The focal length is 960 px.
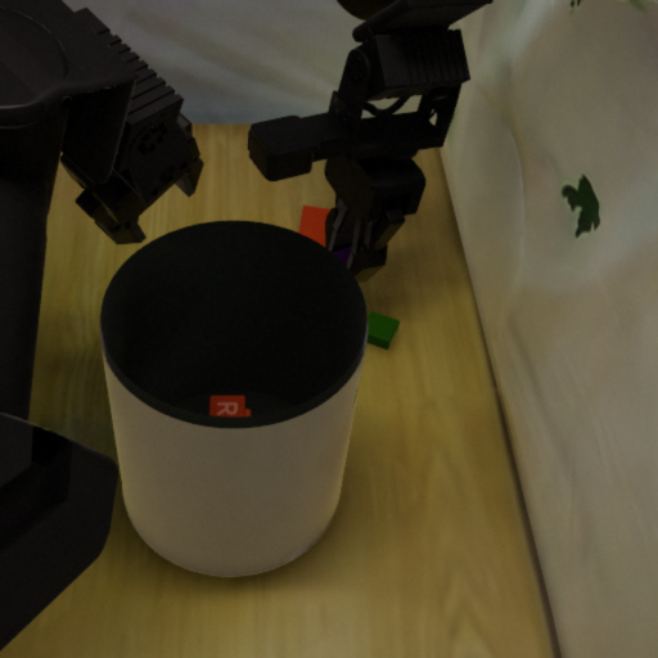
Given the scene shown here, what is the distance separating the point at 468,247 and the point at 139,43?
1.459ft

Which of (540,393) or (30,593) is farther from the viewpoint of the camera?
(540,393)

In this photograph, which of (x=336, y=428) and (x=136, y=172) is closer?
(x=136, y=172)

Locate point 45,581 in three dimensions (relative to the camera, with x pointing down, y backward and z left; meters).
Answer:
(0.095, -0.360, 0.106)

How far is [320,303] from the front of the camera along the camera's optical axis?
2.479ft

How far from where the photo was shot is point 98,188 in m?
0.655

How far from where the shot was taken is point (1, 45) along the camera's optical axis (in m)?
0.464

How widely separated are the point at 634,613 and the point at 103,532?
383 mm

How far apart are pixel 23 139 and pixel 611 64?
35.7cm

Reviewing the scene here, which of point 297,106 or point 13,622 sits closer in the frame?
point 13,622

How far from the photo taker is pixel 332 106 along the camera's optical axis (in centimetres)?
79.9

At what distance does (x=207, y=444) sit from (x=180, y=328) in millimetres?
193

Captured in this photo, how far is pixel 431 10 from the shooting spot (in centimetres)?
73.4

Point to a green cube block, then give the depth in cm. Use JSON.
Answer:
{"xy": [382, 330], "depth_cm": 93.1}

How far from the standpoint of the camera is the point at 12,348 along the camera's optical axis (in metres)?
0.433

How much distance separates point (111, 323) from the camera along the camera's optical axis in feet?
2.273

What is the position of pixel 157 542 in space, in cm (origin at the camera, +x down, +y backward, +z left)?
(17.0, -76.3, 13.6)

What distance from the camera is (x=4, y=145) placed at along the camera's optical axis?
460mm

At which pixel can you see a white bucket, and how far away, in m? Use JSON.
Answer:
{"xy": [156, 341], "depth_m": 0.784}
